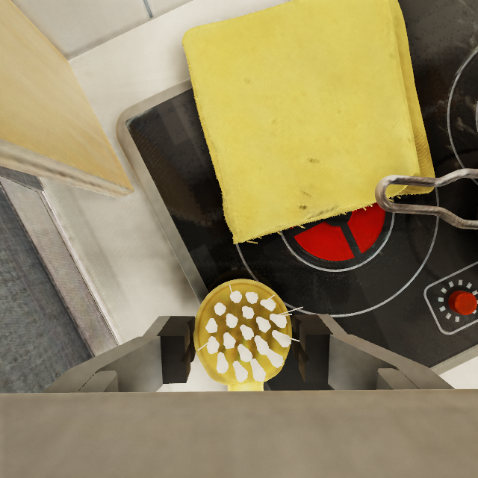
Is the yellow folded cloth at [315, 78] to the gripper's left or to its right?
Right.
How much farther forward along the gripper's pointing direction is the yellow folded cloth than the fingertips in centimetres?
1.7 cm.
